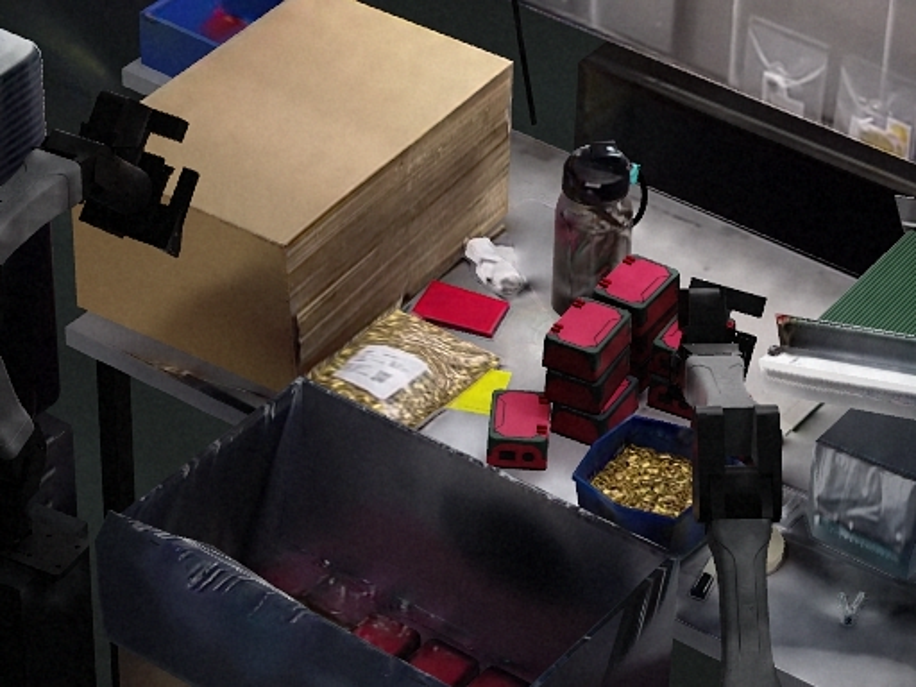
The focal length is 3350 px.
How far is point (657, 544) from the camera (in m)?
3.78
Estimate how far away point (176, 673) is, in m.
3.83
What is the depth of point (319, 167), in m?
4.11
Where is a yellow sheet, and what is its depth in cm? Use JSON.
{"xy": [476, 403], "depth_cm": 412.9}
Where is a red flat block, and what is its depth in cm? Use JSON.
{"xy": [478, 306], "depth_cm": 428.2}
